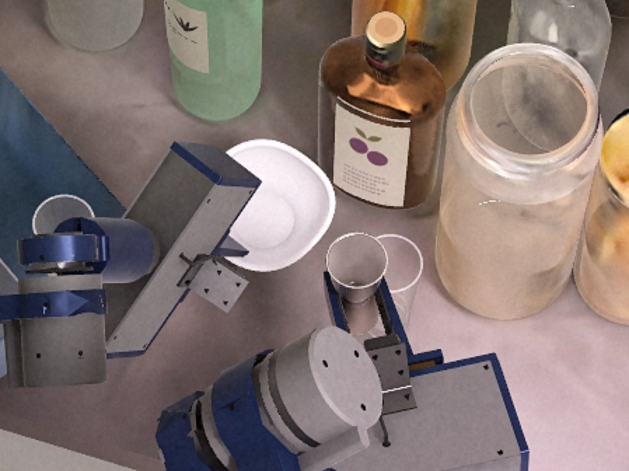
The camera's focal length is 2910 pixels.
the steel jigger at (x=352, y=261) to the green glass bottle at (x=202, y=70) straight line:
0.25 m
the brown liqueur bottle at (x=397, y=152) distance to camera:
2.14 m
3D dist the surface at (x=345, y=293) to the surface at (x=93, y=373):
0.23 m
the large clear glass jar at (x=503, y=121)–the brown liqueur bottle at (x=397, y=152) distance:
0.08 m
point-to-point distance the surface at (x=329, y=52)–the surface at (x=373, y=296):
0.19 m
